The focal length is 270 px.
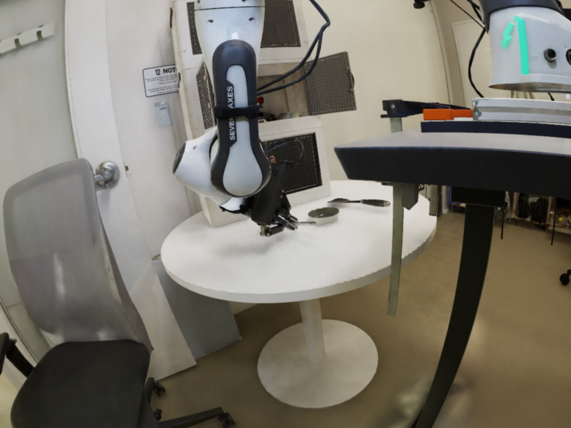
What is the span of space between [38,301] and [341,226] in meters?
1.032

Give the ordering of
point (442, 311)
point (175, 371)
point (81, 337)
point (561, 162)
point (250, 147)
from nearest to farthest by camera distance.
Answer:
point (561, 162) < point (250, 147) < point (81, 337) < point (175, 371) < point (442, 311)

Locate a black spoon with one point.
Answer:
(371, 202)

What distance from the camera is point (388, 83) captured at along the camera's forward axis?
5.640 feet

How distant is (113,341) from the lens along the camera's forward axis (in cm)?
71.6

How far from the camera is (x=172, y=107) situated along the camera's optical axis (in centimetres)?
104.5

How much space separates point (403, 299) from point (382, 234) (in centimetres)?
99.2

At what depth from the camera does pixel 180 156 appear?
0.478 meters

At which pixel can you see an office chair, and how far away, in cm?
[101, 356], 64.9 cm

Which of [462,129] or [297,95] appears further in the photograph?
[297,95]

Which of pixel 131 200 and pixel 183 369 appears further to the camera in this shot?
pixel 183 369

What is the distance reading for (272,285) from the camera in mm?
526

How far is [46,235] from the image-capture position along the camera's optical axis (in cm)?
63.4

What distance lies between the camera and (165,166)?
1.084 meters

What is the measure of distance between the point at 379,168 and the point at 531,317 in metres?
1.567

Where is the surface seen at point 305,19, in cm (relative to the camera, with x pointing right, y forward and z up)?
(11.6, 128.2, 110.5)

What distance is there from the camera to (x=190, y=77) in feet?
2.482

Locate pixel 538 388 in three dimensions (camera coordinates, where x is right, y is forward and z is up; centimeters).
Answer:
(102.7, 60.3, -71.3)

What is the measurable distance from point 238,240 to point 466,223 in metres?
0.584

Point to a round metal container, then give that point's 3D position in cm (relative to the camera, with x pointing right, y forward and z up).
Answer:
(324, 216), at (11.9, 84.0, -0.9)
